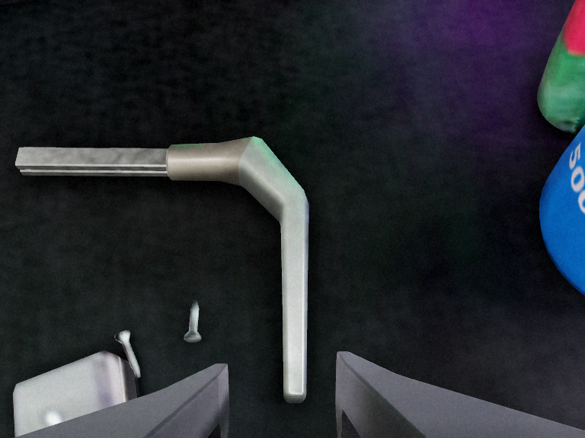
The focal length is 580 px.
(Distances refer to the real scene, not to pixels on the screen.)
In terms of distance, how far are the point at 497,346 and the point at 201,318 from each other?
96mm

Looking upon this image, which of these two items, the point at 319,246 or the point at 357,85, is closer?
the point at 319,246

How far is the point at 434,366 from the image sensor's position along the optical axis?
182mm

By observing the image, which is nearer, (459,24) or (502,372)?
(502,372)

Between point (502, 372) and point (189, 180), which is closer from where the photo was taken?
point (502, 372)

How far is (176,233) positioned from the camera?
0.202 metres

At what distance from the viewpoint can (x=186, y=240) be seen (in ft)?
0.660

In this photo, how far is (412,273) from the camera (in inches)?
7.73

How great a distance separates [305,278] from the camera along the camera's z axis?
0.178 metres

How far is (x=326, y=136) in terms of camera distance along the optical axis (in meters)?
0.221

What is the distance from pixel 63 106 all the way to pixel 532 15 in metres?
0.200

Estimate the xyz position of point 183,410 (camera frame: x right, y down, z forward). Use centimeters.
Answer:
(-1.6, 2.8, 8.4)

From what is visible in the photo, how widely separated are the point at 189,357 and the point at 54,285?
0.174 feet

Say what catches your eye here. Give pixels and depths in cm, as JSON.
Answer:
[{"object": "silver door handle", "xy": [265, 187], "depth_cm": 19.0}, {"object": "small screw", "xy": [123, 338], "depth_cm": 18.1}]

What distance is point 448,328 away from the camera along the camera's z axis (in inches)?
7.40

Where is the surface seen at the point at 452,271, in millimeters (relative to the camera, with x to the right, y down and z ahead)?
(55, 18, 197)

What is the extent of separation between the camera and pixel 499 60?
0.784 feet
